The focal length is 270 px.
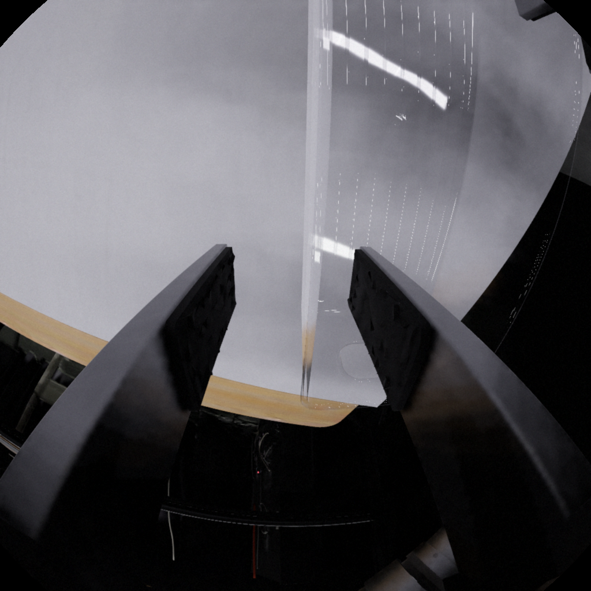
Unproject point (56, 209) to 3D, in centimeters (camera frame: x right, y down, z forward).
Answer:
(-16.7, -6.0, 12.5)

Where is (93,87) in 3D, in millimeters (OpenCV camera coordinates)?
(-114, -117, 85)

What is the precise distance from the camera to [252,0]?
7.0 cm

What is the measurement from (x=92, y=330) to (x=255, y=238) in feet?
0.589

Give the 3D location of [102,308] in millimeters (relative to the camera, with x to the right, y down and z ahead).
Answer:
(-157, 11, 177)

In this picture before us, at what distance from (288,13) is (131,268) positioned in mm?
179

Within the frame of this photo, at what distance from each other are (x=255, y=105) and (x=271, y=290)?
0.364 feet

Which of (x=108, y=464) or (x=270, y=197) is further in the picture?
(x=270, y=197)

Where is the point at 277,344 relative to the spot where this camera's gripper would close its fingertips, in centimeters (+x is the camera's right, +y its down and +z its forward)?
(-1.3, 4.4, 10.8)

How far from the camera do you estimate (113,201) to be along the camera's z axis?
0.129 meters

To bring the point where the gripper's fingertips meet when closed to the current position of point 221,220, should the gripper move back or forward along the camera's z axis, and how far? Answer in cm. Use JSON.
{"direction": "forward", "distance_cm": 5.0}

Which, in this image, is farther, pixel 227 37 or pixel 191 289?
pixel 227 37

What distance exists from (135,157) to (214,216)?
0.060 m

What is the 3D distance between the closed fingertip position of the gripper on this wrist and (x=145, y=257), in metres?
0.116

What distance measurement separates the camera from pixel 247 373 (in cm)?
22.2

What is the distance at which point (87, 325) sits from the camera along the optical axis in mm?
188

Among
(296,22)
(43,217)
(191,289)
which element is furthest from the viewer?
(43,217)

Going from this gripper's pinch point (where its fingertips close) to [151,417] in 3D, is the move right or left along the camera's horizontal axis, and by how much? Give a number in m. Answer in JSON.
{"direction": "left", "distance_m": 0.021}

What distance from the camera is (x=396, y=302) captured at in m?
0.053

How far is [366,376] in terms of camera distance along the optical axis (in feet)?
0.757

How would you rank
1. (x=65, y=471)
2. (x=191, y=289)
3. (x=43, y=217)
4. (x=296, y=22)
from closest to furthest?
1. (x=65, y=471)
2. (x=191, y=289)
3. (x=296, y=22)
4. (x=43, y=217)

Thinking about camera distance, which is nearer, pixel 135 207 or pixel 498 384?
pixel 498 384

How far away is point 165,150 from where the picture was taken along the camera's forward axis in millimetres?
116

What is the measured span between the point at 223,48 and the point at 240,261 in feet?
0.402

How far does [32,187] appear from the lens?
11.2cm

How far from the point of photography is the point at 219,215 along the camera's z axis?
14.0 cm

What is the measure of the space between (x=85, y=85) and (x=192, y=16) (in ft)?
0.238
